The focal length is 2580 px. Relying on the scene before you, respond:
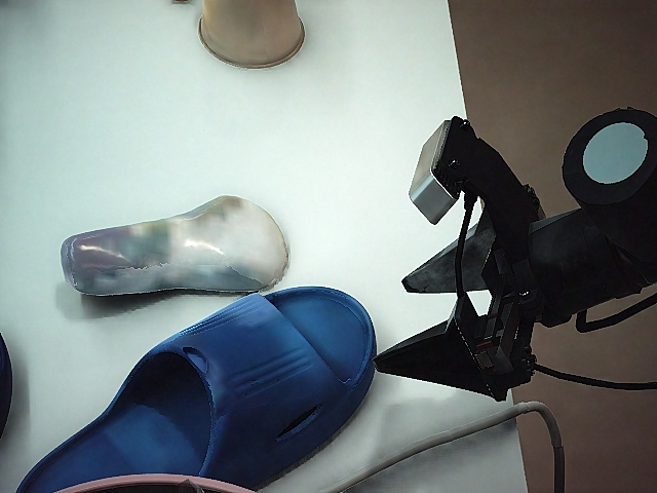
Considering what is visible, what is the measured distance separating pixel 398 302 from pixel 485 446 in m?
0.129

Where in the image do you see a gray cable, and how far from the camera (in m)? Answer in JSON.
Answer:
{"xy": [338, 489], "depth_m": 1.625}

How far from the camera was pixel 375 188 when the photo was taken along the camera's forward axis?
5.891ft

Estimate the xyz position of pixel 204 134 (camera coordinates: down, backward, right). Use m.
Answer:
(-0.080, -1.832, -0.088)

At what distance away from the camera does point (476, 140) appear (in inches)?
58.30

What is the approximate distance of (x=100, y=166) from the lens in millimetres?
1815

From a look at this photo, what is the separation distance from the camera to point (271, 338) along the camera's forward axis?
1.629 metres

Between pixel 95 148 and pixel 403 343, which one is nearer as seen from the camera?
pixel 403 343

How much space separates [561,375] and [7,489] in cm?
39.4

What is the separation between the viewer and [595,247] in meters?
1.449

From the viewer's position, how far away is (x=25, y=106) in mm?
1853

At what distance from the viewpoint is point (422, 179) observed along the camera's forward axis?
1.442m

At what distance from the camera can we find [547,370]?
4.795ft

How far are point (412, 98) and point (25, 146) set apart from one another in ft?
0.913

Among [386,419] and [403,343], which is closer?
[403,343]

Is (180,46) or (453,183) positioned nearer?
(453,183)

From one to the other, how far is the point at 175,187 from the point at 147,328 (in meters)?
0.124

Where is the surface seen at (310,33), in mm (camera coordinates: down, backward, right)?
(-156, -1890, -13)
